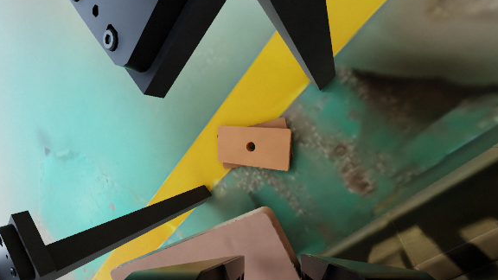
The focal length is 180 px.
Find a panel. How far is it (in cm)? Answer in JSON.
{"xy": [272, 144], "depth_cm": 43.6}
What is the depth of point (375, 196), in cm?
38.0
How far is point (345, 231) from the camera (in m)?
0.411
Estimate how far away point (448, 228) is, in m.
0.155
